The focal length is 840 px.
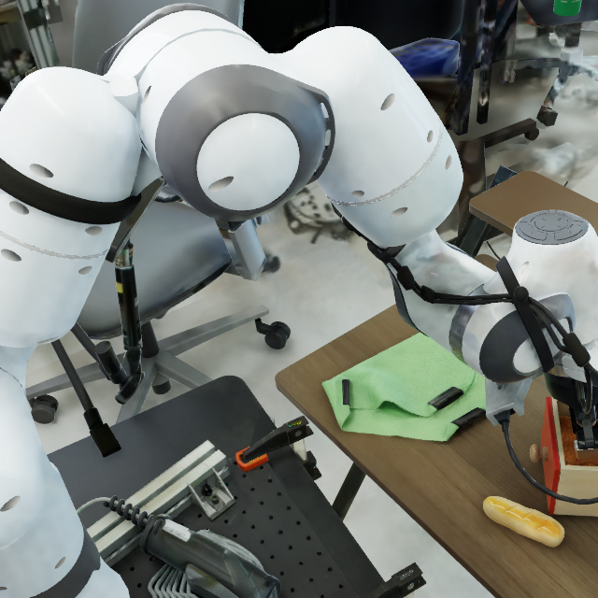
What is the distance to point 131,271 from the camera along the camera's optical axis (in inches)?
45.61

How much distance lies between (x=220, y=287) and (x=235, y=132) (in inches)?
81.32

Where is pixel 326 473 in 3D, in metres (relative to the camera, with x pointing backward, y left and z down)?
(-1.998, -0.066, 0.415)

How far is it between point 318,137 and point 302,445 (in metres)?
0.664

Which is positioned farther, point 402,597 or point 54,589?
point 402,597

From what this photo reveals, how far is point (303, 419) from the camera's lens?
1.121 m

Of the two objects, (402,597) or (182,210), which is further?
(182,210)

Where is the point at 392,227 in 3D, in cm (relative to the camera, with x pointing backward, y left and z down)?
(-67.1, -7.5, -5.7)

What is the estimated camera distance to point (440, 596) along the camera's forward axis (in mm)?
1731

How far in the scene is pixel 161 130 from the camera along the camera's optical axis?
0.534 m

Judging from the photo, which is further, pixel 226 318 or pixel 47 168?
pixel 226 318

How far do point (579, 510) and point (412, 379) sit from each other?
30.7cm

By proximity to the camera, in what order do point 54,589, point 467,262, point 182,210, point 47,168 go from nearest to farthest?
point 47,168 → point 54,589 → point 467,262 → point 182,210

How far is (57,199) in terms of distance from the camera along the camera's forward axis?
551 millimetres

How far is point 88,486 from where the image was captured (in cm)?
112.2

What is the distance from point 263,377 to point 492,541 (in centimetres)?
128.9

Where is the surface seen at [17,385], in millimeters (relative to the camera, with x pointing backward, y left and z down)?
(-685, 230, 70)

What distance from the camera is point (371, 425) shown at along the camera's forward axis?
117.0cm

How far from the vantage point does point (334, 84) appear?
59.2 cm

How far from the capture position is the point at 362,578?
3.231 ft

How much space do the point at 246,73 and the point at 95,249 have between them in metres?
0.169

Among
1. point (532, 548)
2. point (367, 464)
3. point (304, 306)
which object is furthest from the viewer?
point (304, 306)

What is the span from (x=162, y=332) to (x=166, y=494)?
1430 millimetres
